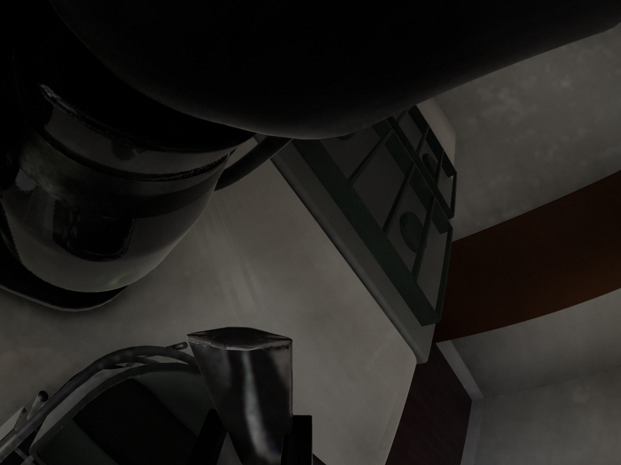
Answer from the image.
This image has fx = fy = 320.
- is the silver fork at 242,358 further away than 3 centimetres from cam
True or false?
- true
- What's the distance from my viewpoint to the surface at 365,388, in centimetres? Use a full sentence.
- Along the camera's viewing axis, the surface at 365,388 is 37.7 centimetres out.
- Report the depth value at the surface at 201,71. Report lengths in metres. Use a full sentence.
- The distance from the camera to the surface at 201,71 is 0.040 metres.
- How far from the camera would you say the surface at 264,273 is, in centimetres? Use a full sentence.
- The range from the camera to the surface at 264,273 is 33.2 centimetres.
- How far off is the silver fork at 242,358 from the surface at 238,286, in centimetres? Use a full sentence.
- The segment joining the surface at 238,286 and the silver fork at 242,358 has a length of 25.9 centimetres.
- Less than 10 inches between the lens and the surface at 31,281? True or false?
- true
